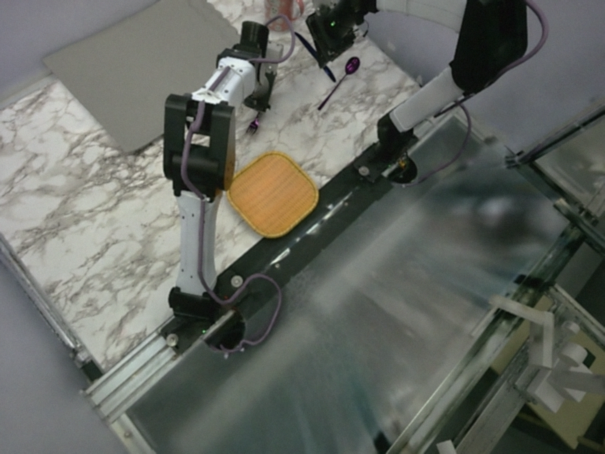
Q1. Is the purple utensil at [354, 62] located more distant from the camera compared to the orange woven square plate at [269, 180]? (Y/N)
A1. Y

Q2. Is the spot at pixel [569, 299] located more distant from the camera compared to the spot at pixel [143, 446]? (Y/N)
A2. Y

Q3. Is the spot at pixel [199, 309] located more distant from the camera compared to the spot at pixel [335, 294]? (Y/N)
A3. N

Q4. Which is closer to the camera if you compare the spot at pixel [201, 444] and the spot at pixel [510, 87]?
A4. the spot at pixel [201, 444]

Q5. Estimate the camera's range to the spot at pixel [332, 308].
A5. 72.5 centimeters

